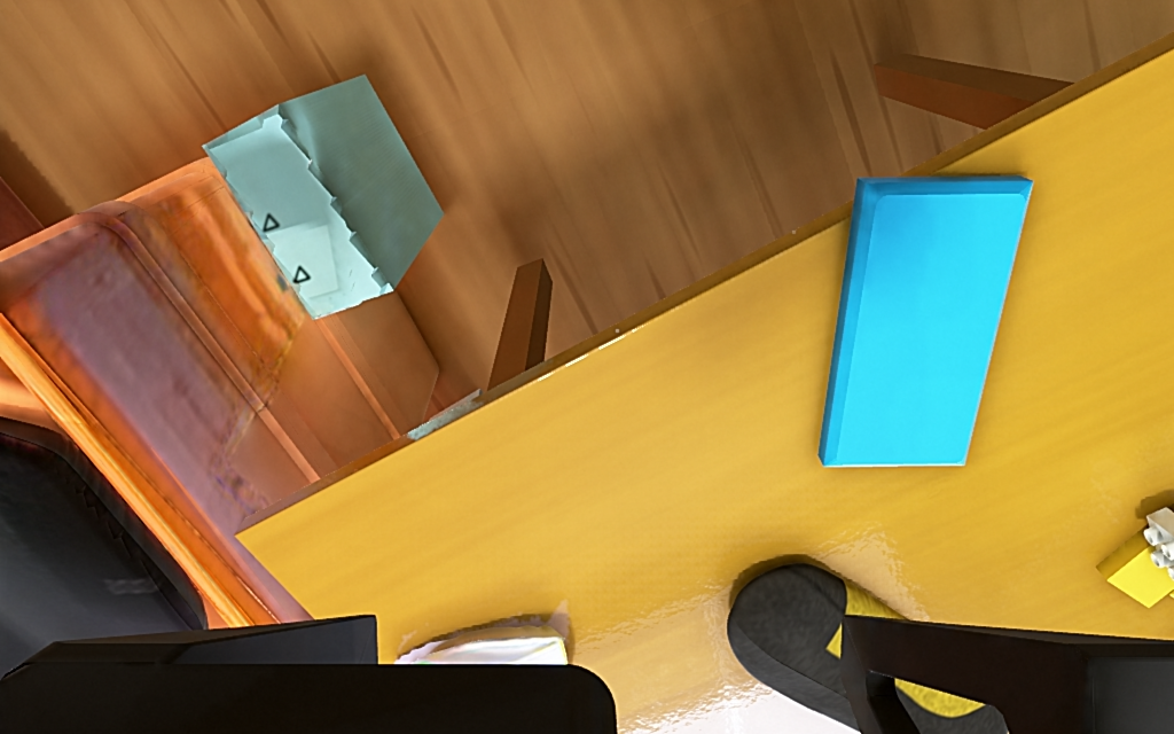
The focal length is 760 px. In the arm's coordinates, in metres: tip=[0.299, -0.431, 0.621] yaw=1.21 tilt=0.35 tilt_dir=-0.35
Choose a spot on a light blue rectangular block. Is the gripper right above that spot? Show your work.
Light blue rectangular block: at (944, 278)
Where the gripper would land: (589, 135)
Offset right in the picture ≈ 0.140 m
Offset up in the picture ≈ 0.024 m (measured parallel to the ground, though from here the point appears below the landing spot)
Picture right, in the arm's axes = (cos(yaw), sin(yaw)) = (cos(1.21), sin(1.21)) = (0.353, 0.936)
Picture up, in the arm's axes = (-sin(yaw), cos(yaw)) = (-0.936, 0.353)
Move = offset right × picture right + offset up × picture up = 0.140 × (0.353, 0.936) + 0.024 × (-0.936, 0.353) = (0.027, 0.140) m
Goal = tip + move = (0.299, -0.431) + (0.027, 0.140) = (0.326, -0.291) m
Length of the move = √(0.027² + 0.140²) = 0.143 m
Lined up (within 0.02 m)? 0.143 ≥ 0.02, so no
